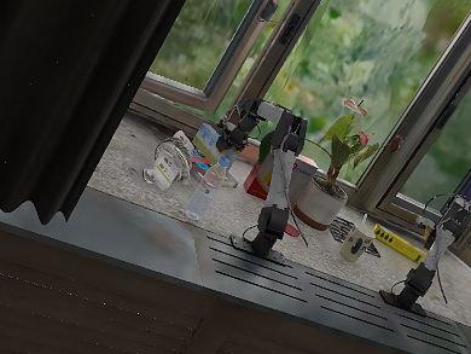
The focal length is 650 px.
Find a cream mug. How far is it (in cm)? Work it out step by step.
Pixel: (349, 250)
Edges: (344, 258), (367, 227)
Apparent size = √((367 − 344)² + (258 − 227)²) = 39 px
Actual size ≈ 15.2 cm
Distance = focal length × actual size ÷ apparent size = 650 × 15.2 ÷ 39 = 253.3 cm
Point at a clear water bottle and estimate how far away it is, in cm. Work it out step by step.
Pixel: (214, 183)
Edges: (190, 217), (221, 165)
Apparent size = √((221 − 190)² + (217 − 165)²) = 61 px
Actual size ≈ 19.1 cm
Distance = focal length × actual size ÷ apparent size = 650 × 19.1 ÷ 61 = 203.5 cm
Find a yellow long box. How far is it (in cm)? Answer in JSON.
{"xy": [387, 241], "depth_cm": 282.0}
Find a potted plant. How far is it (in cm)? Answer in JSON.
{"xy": [309, 212], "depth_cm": 250.8}
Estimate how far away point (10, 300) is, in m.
1.611
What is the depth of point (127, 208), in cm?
186.3
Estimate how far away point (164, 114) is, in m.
2.476
